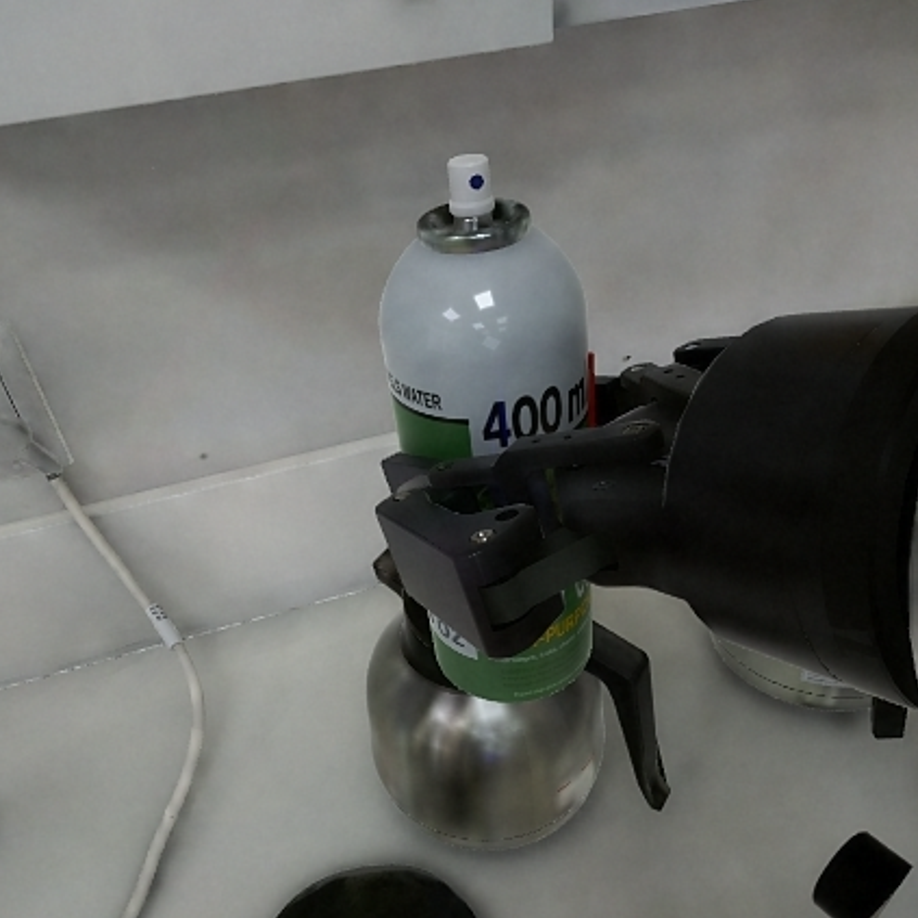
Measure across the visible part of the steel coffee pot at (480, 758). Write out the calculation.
Actual size ≈ 18.0 cm
Edges: (368, 729), (654, 729)
Size in pixels = 654 − 368 = 286 px
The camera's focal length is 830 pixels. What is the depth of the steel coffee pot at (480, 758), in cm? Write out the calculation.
Distance = focal length × actual size / size in pixels = 830 × 18.0 / 286 = 52.2 cm
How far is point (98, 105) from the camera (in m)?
0.242
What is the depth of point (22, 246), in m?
0.548
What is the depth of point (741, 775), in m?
0.578
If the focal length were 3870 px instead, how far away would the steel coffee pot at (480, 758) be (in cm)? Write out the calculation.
Distance = focal length × actual size / size in pixels = 3870 × 18.0 / 286 = 243.6 cm
